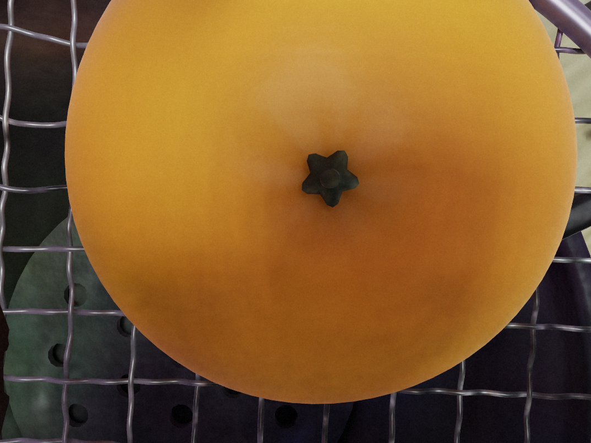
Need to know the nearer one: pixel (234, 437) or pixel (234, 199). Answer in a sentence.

Looking at pixel (234, 437) and pixel (234, 199), the camera sits closer to pixel (234, 199).

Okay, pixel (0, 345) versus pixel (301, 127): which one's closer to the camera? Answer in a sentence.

Between pixel (0, 345) and pixel (301, 127), the one closer to the camera is pixel (301, 127).

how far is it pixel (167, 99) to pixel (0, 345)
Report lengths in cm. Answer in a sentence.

In the real scene, pixel (167, 99) and pixel (0, 345) are separated by 4.8 cm, point to point.

